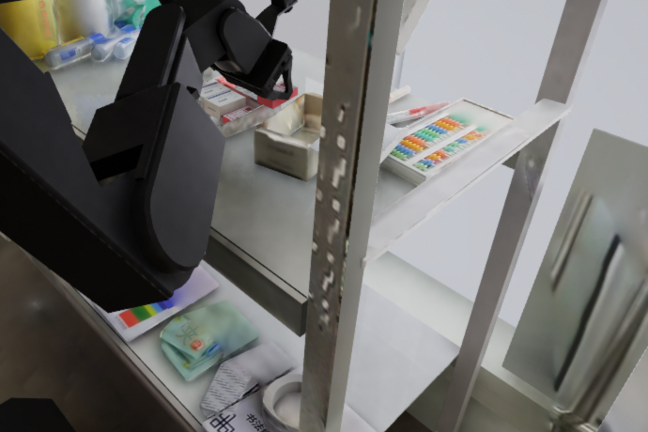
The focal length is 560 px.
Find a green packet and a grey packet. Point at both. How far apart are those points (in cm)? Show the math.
Green packet: at (188, 341), depth ≈ 110.8 cm
Grey packet: at (267, 362), depth ≈ 107.8 cm
Difference in the image plane ≈ 16.0 cm
Depth difference = 110.8 - 107.8 = 3.0 cm
Straight-line distance = √(difference in the image plane² + depth difference²) = √(16.0² + 3.0²) = 16.3 cm
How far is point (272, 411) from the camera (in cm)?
95.9
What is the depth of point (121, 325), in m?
1.146
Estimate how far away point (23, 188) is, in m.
0.349
